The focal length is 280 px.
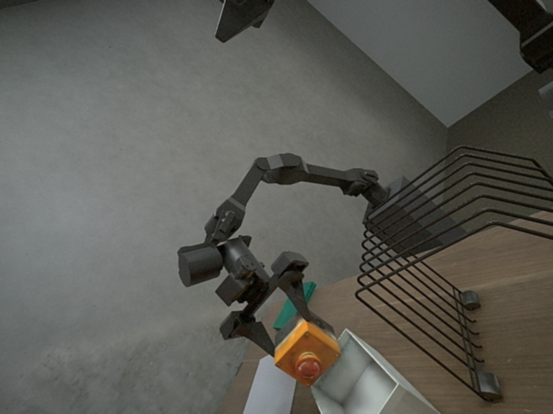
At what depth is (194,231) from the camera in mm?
1100

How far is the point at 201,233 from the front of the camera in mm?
1109

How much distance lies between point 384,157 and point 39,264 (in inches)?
76.82

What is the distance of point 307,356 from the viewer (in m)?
0.403

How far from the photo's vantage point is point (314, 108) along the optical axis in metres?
1.868

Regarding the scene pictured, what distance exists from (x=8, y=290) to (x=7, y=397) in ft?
0.860

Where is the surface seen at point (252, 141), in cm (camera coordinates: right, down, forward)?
(-12.5, -33.7, 146.4)

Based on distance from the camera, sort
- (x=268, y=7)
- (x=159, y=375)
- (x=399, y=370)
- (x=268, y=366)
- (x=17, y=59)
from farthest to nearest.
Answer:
(x=17, y=59) → (x=159, y=375) → (x=268, y=366) → (x=399, y=370) → (x=268, y=7)

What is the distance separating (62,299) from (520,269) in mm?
1064

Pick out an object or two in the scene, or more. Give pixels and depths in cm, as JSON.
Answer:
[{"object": "button box", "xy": [307, 341], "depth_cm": 41.4}, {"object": "black wire file holder", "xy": [471, 301], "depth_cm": 40.6}]

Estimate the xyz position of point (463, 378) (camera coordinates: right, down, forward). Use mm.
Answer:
(240, 220, 364)

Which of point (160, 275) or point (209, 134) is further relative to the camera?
point (209, 134)

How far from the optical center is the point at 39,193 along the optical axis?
911 millimetres

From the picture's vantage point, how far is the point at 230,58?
1.686 metres

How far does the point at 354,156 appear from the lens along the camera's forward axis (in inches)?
72.49

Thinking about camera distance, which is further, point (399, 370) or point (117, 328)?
point (117, 328)

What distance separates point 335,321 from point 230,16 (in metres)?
0.634

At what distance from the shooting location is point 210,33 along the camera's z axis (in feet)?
5.585
